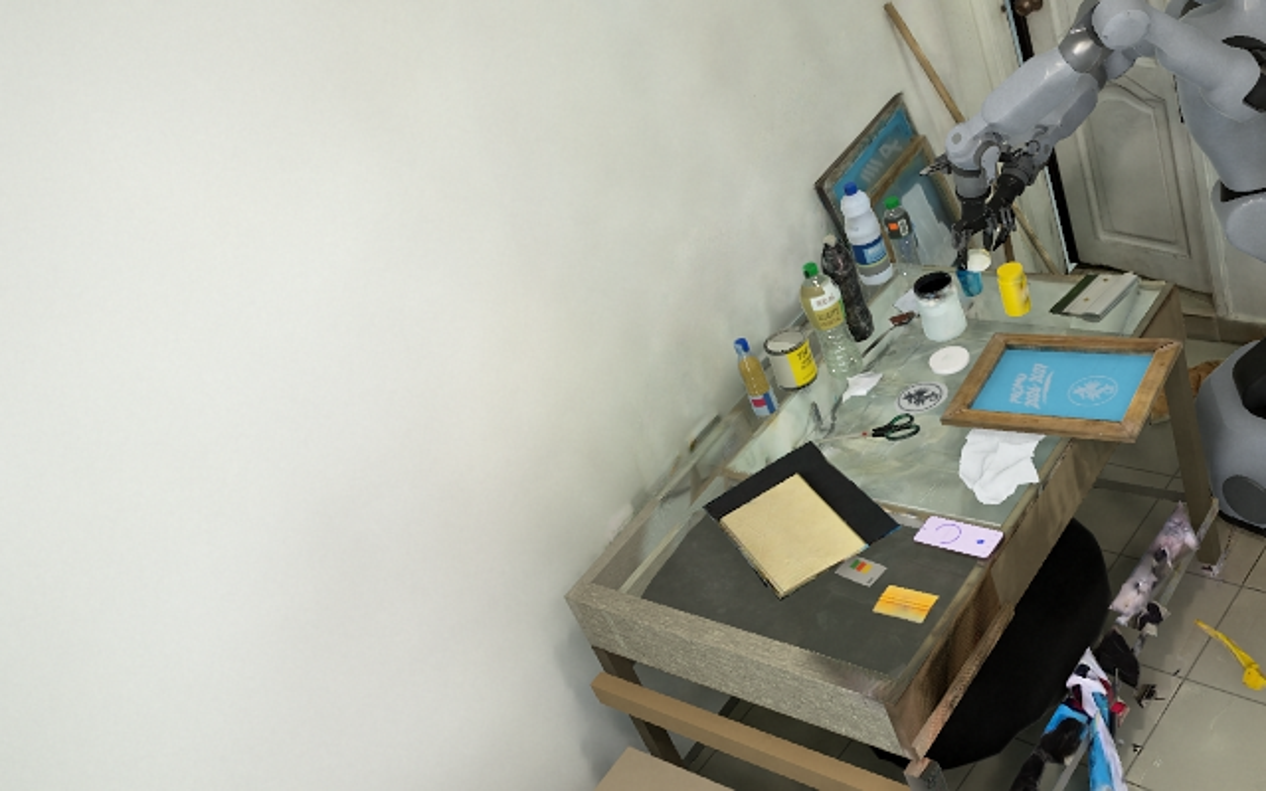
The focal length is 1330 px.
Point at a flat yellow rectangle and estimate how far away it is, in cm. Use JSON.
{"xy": [908, 604], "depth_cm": 235.3}
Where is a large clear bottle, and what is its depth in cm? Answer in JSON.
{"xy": [829, 303], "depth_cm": 284.6}
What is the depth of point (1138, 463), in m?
3.574
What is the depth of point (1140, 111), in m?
3.660
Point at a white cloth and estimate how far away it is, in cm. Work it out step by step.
Position in the image: (984, 465)
Edge pixels: (961, 463), (1036, 471)
Apparent size = sqrt((1036 - 961)^2 + (471 - 463)^2) = 75 px
Physical size: about 14.7 cm
Depth = focal length * physical size / apparent size = 1330 * 14.7 / 75 = 260.7 cm
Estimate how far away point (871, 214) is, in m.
3.152
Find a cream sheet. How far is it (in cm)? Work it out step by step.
Position in the image: (792, 511)
Edge pixels: (758, 563), (827, 504)
Apparent size = sqrt((827 - 758)^2 + (563 - 504)^2) = 91 px
Physical size: about 18.8 cm
Depth = focal length * physical size / apparent size = 1330 * 18.8 / 91 = 274.8 cm
